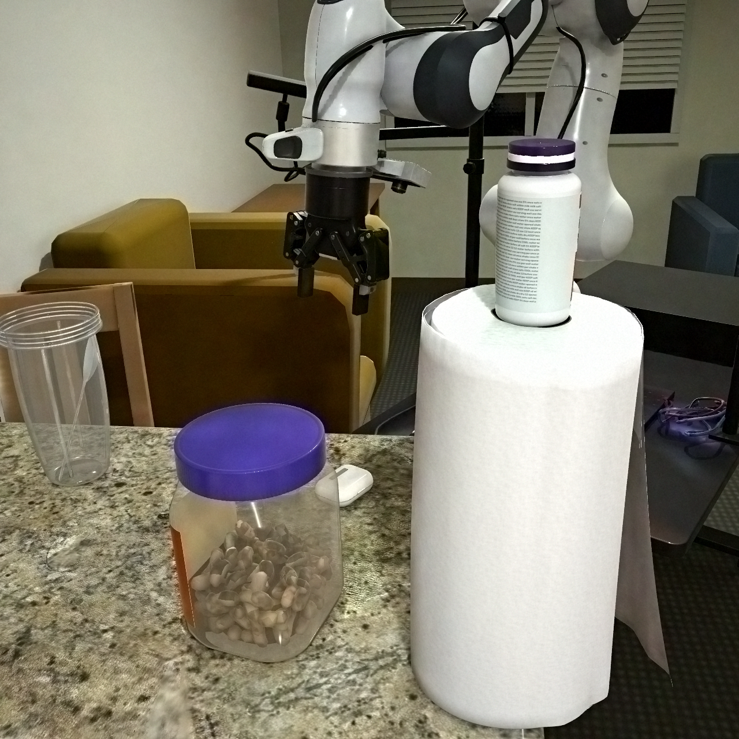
Determine the physical width of the paper towel roll. -> Roughly 6.7 inches
Judging by the image, how wide do you think the white bottle near <539, 208> is? -> Roughly 1.9 inches
How far does the white bottle near <539, 208> extend at its longest? -> Roughly 3.9 inches
Based on this photo, what's the distance between the paper towel roll near <521, 564> and the clear container near <49, 340>? -> Roughly 20.6 inches
